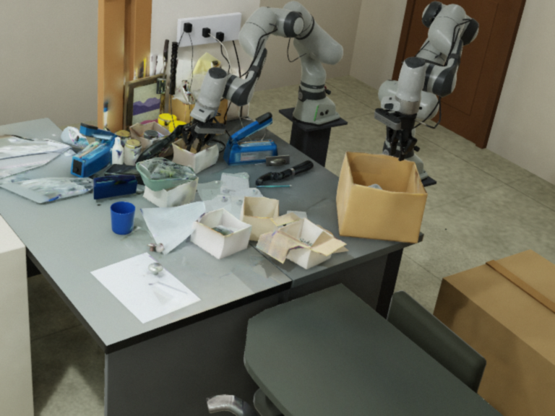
the blue heat sealer at (85, 168) to the white sheet at (121, 278) depth separation:
0.50 metres
the surface at (379, 305) to the white carton at (235, 245) depth separation:
0.93 metres
the surface at (324, 35) to the large brown cardboard box at (356, 204) depth separation:
0.64 metres
depth reading for the surface at (182, 352):
2.51 metres
estimated depth of the surface at (155, 228):
2.80 metres
